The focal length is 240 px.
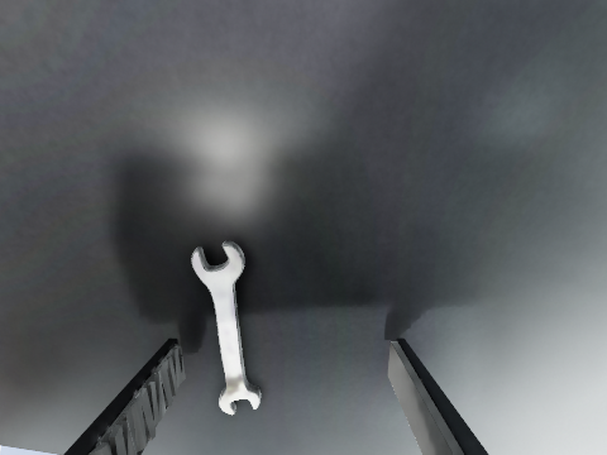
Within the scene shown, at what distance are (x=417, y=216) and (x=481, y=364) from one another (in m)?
0.11

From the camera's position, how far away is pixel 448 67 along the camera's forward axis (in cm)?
8.2

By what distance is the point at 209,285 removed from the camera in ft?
0.34

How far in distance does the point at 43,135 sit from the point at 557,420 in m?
0.34

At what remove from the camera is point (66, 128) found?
79 mm

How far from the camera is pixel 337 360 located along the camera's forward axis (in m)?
0.13

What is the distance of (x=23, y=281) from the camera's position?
100mm

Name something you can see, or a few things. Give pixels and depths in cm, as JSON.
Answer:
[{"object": "silver open end wrench", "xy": [229, 344], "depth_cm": 11.7}]

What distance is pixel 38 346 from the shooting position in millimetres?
114

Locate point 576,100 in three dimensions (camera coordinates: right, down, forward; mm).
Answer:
(100, -47, 89)

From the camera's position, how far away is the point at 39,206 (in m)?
0.09

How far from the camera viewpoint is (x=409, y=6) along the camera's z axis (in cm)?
7.4

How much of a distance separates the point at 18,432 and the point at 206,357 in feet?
0.42

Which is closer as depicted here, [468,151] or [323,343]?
[468,151]

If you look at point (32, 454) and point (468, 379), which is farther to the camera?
point (32, 454)

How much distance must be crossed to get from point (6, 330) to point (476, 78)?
22.2 cm

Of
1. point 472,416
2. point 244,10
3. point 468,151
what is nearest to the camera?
point 244,10

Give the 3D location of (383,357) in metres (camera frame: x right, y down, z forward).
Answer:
(0.045, 0.073, 0.136)
